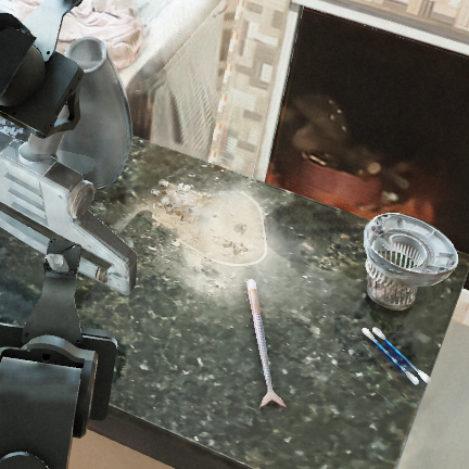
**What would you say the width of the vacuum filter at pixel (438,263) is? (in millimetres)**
86 millimetres

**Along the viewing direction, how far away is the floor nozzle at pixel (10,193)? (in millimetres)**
1051 millimetres

